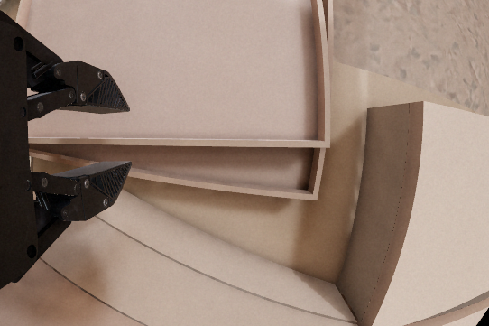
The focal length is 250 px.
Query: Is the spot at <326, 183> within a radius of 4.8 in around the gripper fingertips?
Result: nope
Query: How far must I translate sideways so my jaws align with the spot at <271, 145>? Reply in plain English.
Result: 4.9 in to the right, more or less.
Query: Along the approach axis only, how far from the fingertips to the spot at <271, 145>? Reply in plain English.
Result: 0.9 in along the approach axis.
